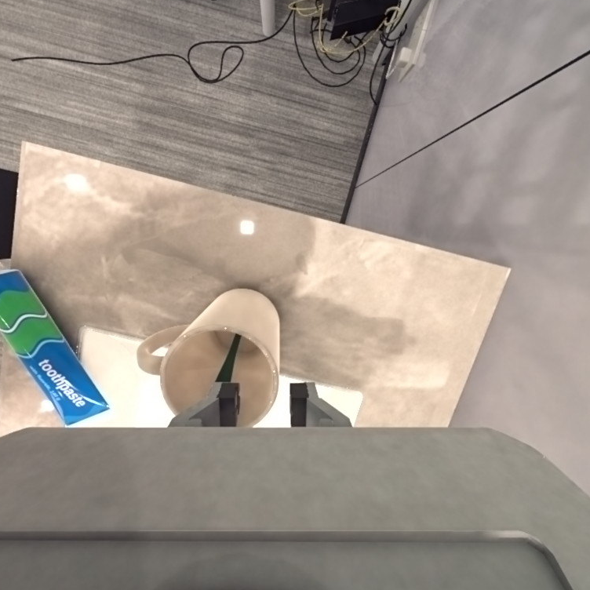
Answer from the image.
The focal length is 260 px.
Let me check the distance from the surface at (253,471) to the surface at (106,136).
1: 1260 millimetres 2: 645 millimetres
1
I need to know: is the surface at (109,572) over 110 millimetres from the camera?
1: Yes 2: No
2
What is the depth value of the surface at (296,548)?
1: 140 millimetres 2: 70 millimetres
2
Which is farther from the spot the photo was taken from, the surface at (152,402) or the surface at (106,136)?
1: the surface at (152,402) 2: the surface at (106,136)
2
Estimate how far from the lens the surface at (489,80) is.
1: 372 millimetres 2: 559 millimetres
1
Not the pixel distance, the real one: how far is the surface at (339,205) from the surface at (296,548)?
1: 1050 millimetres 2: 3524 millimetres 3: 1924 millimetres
1
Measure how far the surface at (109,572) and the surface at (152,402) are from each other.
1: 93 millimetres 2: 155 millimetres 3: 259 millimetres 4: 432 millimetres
4
